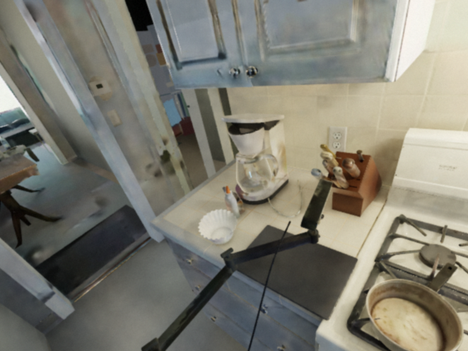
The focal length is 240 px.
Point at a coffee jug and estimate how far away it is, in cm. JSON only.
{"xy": [260, 179], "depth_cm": 94.4}
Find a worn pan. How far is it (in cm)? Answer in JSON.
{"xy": [411, 335], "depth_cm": 51.3}
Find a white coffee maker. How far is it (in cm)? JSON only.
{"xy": [263, 136], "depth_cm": 89.1}
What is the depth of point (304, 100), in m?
0.953
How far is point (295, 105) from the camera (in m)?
0.989
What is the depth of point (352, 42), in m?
0.501
